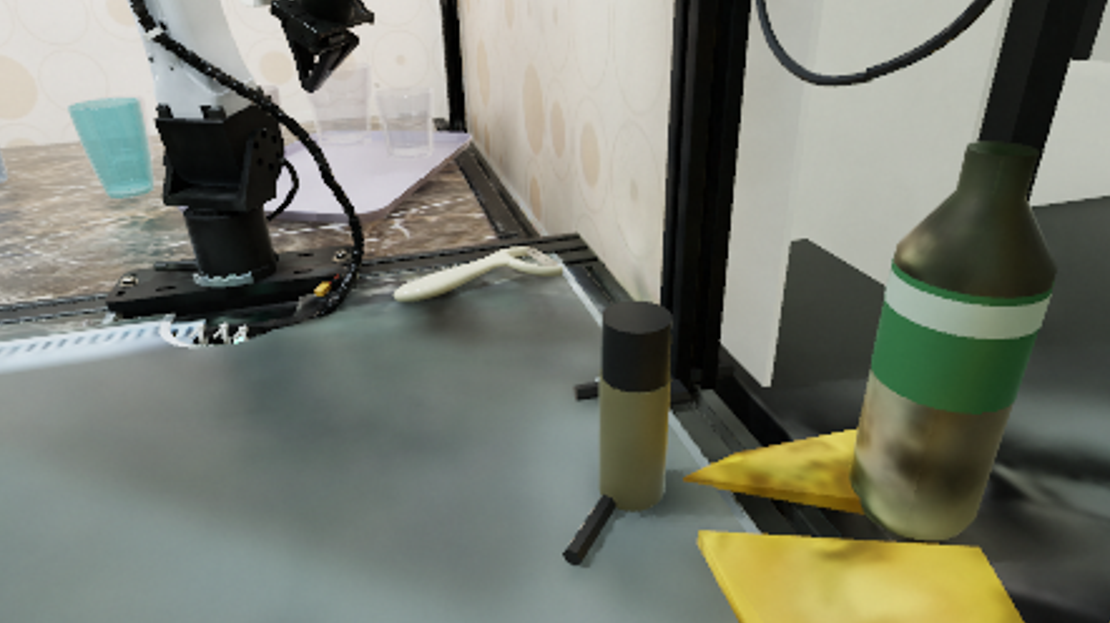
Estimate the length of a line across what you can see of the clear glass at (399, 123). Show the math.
Real size ≈ 7.3 cm
Edge pixels: (379, 123), (431, 123)
Size in the image = 431 - 379 = 52 px
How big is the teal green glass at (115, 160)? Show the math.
Real size ≈ 13.4 cm
Edge pixels: (102, 98), (124, 198)
Size in the image = √((124 - 102)² + (198 - 98)²) = 102 px
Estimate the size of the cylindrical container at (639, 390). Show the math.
Real size ≈ 10.7 cm
Edge pixels: (631, 511), (637, 301)
Size in the image = √((637 - 631)² + (511 - 301)²) = 210 px
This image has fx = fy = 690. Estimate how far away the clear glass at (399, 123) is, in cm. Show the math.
Depth = focal length × real size / size in the image = 690 × 7.3 / 52 = 96.9 cm
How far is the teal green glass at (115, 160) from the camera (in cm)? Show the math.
Depth = focal length × real size / size in the image = 690 × 13.4 / 102 = 90.6 cm
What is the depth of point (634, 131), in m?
0.53
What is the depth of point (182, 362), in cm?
50.0
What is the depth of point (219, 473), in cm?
38.9
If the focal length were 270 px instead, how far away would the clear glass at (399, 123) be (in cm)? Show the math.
Depth = focal length × real size / size in the image = 270 × 7.3 / 52 = 37.9 cm
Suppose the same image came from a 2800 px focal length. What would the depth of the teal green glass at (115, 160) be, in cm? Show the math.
Depth = focal length × real size / size in the image = 2800 × 13.4 / 102 = 367.8 cm
